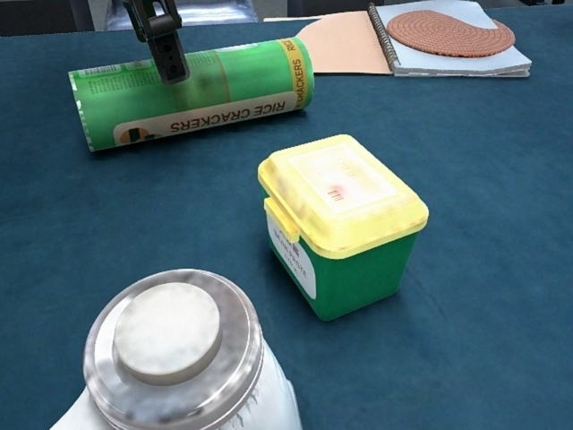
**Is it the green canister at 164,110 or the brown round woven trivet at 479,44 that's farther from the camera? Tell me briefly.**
The brown round woven trivet, by depth.

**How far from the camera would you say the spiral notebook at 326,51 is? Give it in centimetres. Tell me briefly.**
57.6 cm.

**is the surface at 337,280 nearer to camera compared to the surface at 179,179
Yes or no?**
yes

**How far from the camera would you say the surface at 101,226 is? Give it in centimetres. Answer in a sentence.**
It's roughly 34.4 cm from the lens.

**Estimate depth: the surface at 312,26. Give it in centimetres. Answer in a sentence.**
I'd estimate 64.8 cm.

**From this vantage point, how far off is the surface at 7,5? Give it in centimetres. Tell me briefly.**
72.5 cm or so.

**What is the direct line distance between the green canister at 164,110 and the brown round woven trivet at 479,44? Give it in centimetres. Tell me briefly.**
38.7 cm or so.

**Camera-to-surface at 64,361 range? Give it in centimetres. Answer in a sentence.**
The camera is 26.2 cm from the surface at 64,361.

